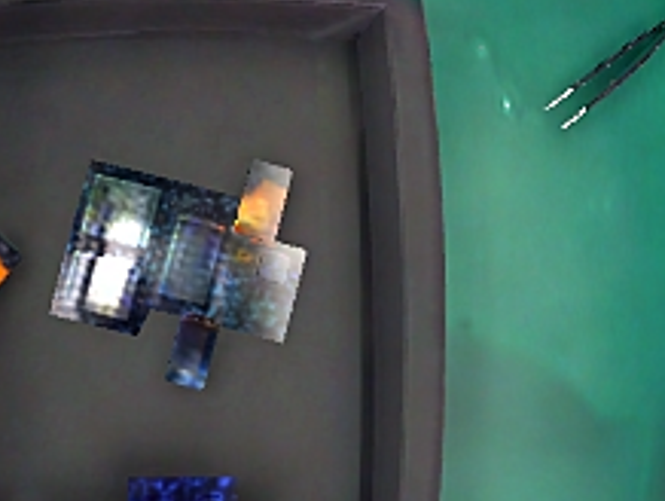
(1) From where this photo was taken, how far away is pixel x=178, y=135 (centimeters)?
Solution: Its depth is about 18.1 cm.
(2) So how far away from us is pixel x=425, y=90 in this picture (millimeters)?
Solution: It's about 178 mm away.
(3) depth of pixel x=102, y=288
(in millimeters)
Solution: Approximately 169 mm.
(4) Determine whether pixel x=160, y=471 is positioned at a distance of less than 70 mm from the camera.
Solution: nope
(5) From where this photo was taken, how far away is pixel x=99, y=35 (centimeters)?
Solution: I'd estimate 17.8 cm.
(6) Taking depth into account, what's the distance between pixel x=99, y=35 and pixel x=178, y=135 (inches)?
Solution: About 1.7 in, straight-line.
